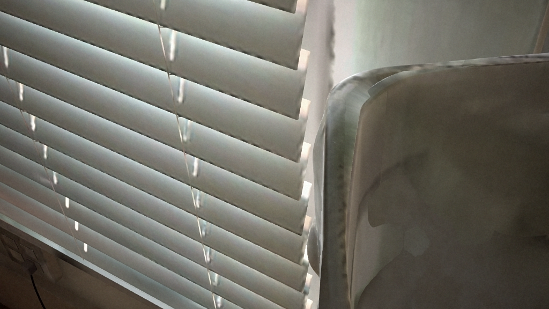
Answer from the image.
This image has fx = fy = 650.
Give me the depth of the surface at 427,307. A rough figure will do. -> ~33 cm.
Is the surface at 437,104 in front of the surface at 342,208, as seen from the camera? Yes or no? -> No.
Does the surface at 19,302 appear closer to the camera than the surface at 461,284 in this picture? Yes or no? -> No.
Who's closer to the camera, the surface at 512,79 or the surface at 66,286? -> The surface at 512,79.
